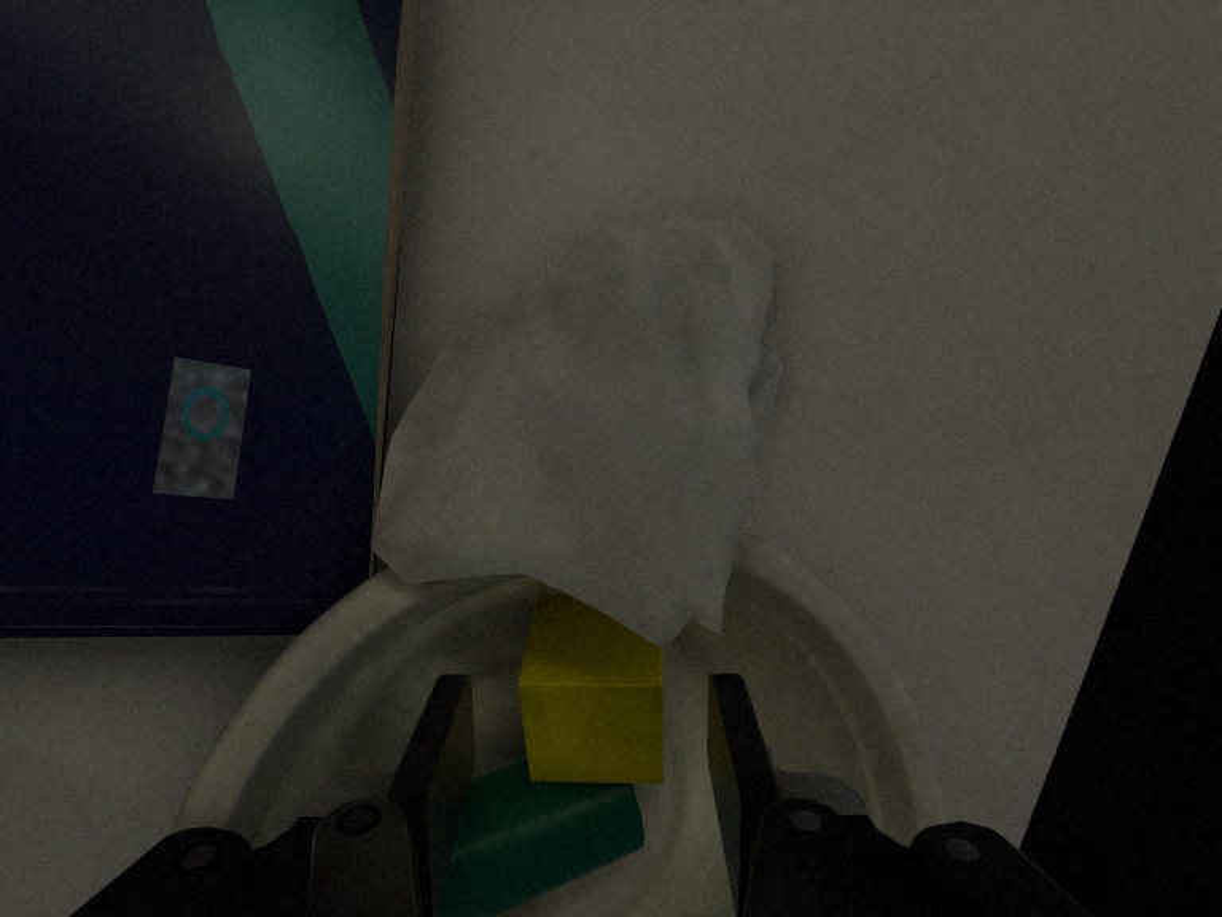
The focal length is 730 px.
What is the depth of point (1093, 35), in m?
0.272
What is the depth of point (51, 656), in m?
0.163
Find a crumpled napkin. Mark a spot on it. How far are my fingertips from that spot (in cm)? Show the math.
Where the fingertips would meet: at (590, 715), depth ≈ 14.6 cm
Crumpled napkin: at (672, 371), depth ≈ 13.8 cm
Forward = object depth - fingertip depth = 13.8 - 14.6 = -0.8 cm
Right of the fingertips ≈ 1.6 cm
Down from the fingertips ≈ -6.8 cm
Distance = √(forward² + right² + down²) = √((-0.8)² + 1.6² + (-6.8)²) = 7.0 cm
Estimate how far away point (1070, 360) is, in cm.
25.7
